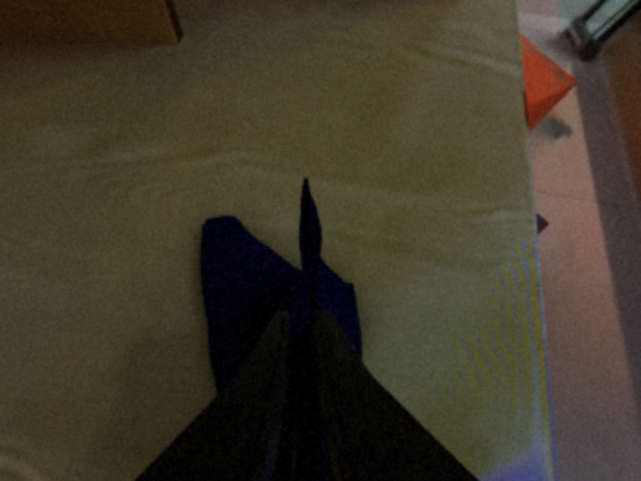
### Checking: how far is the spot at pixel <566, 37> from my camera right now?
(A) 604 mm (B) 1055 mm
B

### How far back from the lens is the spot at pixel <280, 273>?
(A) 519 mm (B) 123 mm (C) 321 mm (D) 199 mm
D

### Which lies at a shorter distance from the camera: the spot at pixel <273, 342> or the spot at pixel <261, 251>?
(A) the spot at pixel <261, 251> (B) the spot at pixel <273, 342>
B

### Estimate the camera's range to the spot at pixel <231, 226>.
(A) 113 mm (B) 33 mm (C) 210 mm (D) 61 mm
C

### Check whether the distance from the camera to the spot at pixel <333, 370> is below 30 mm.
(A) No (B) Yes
A

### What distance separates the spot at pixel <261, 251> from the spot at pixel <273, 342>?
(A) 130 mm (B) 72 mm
A

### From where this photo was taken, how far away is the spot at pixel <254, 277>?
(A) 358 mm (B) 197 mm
B

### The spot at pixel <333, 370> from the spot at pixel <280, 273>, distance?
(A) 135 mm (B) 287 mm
A

